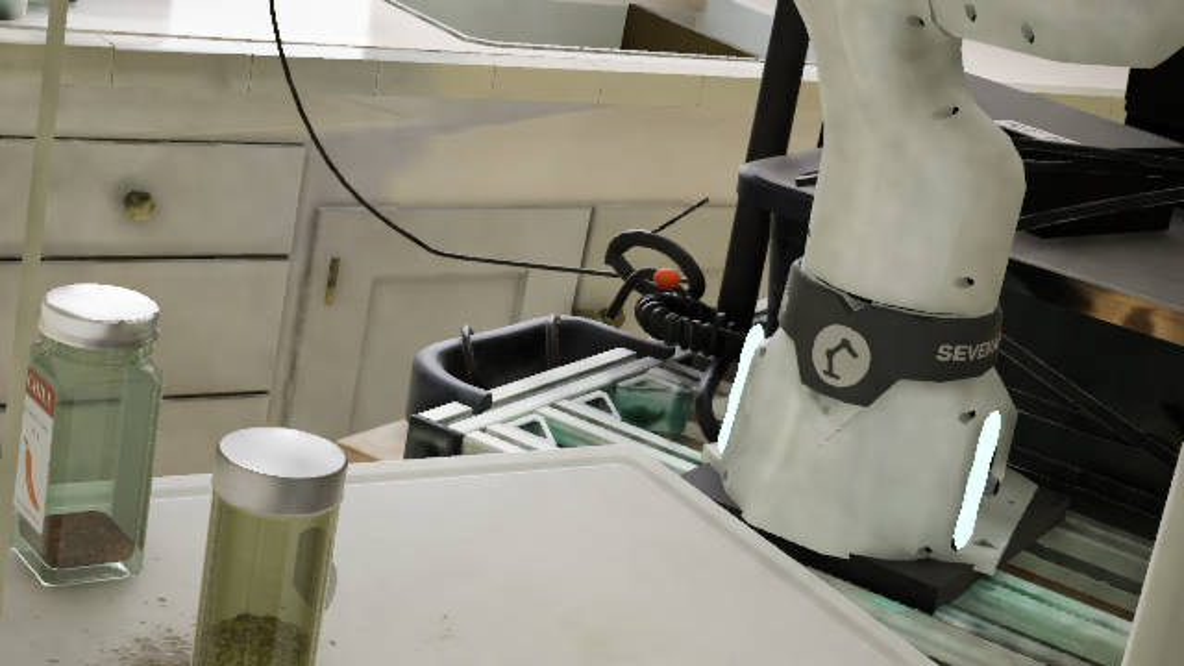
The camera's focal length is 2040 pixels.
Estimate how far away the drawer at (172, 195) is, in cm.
222.2
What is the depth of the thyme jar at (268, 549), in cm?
68.5
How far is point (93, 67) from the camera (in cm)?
201.0
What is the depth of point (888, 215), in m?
1.062
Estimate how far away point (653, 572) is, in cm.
86.5
